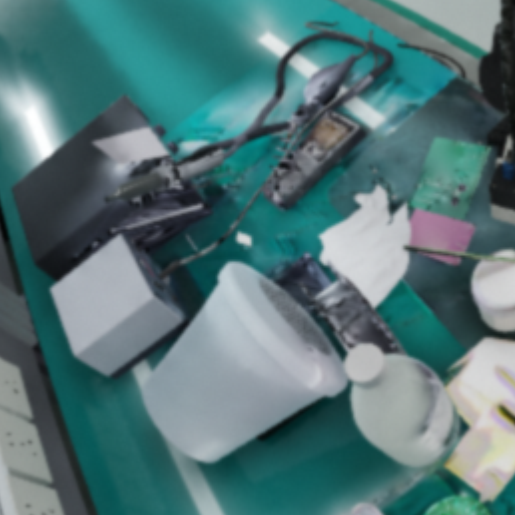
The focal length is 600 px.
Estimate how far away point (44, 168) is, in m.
0.897
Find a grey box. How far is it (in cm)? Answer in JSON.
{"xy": [110, 318], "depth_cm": 69.0}
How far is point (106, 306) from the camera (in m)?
0.705
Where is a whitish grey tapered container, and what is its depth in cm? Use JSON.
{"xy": [210, 414], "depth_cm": 53.2}
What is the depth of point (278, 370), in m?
0.505
